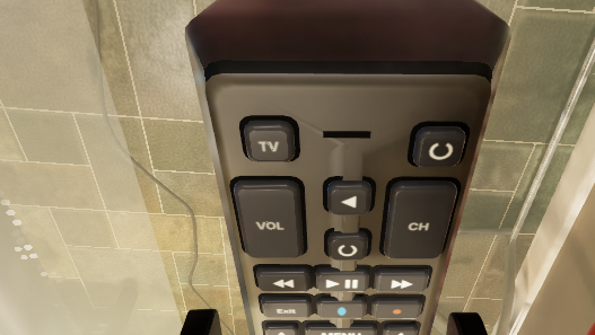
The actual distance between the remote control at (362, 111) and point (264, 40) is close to 18mm.
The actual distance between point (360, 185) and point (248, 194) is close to 19mm.
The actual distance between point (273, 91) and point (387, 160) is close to 22mm.
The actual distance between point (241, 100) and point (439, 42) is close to 30mm.
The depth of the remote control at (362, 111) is 65mm.
